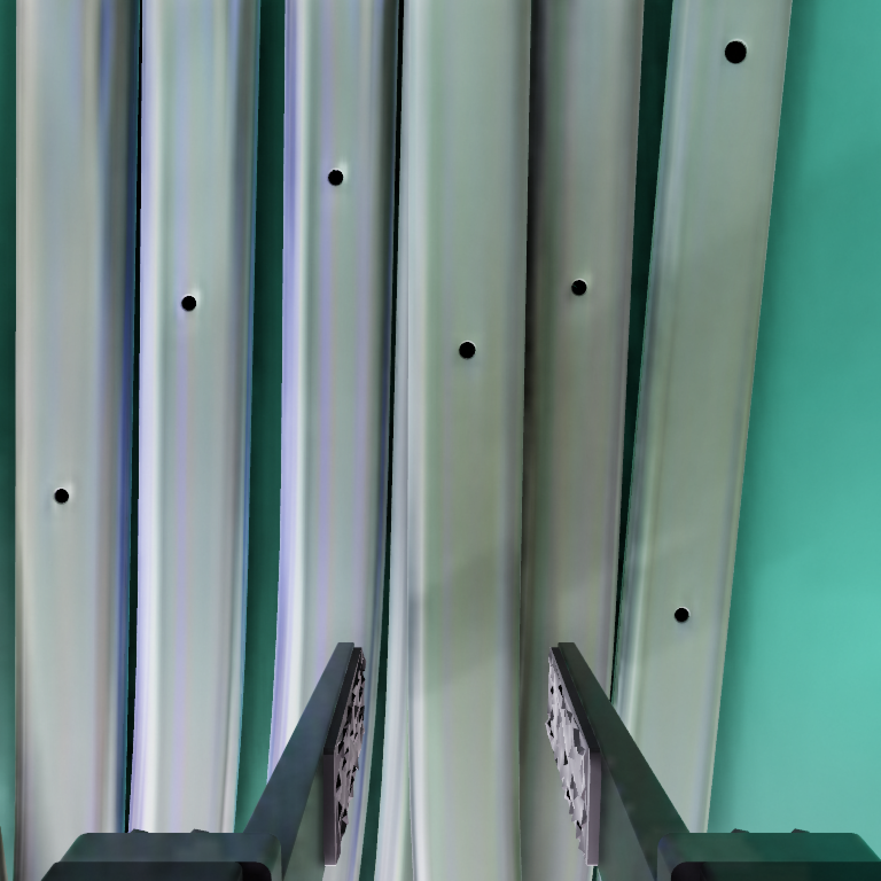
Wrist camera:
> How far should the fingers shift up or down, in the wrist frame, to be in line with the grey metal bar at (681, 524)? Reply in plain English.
In the end effector frame, the vertical misalignment between the approach axis and the grey metal bar at (681, 524) is 37 mm up.
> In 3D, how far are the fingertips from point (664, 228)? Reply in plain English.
The gap from the gripper tips to point (664, 228) is around 126 mm.
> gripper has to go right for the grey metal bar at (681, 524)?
yes
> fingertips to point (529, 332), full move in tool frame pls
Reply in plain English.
The end effector reaches point (529, 332) with its fingertips after moving 19 mm to the right, 86 mm up and 20 mm forward.
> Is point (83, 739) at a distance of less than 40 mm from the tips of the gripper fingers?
no
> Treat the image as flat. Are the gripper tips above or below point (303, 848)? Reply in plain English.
In the image, the gripper tips are above point (303, 848).
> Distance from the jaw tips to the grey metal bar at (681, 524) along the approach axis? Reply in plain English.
In the gripper's forward direction, the gap from the tips to the grey metal bar at (681, 524) measures 18 mm.
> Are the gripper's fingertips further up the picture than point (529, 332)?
No.
